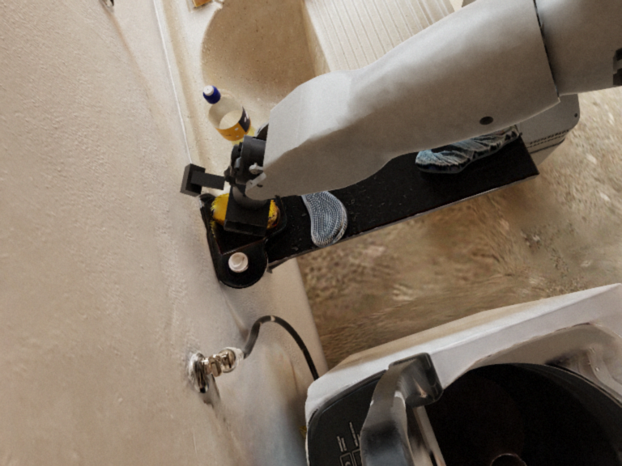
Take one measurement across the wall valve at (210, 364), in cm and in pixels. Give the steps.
Real span ≈ 6.5 cm
Endpoints: (192, 380), (231, 347)
Span in pixels = √((231 - 192)² + (380 - 347)²) = 51 px
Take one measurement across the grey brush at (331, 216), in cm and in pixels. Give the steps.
Real span ≈ 6.7 cm
Endpoints: (311, 221), (347, 213)
Span in pixels = √((347 - 311)² + (221 - 213)²) = 37 px
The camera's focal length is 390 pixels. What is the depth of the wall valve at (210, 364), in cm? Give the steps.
Distance from the camera = focal length · real span / span in pixels = 390 · 6.5 / 51 = 49.7 cm
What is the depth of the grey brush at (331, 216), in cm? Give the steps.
Distance from the camera = focal length · real span / span in pixels = 390 · 6.7 / 37 = 70.6 cm
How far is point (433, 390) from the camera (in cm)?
55.8
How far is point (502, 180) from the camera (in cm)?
68.3
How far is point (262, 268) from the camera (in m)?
0.705
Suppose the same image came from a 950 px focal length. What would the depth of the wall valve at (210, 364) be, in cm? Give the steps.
Distance from the camera = focal length · real span / span in pixels = 950 · 6.5 / 51 = 121.1 cm
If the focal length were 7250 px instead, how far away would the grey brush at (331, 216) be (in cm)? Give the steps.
Distance from the camera = focal length · real span / span in pixels = 7250 · 6.7 / 37 = 1312.8 cm
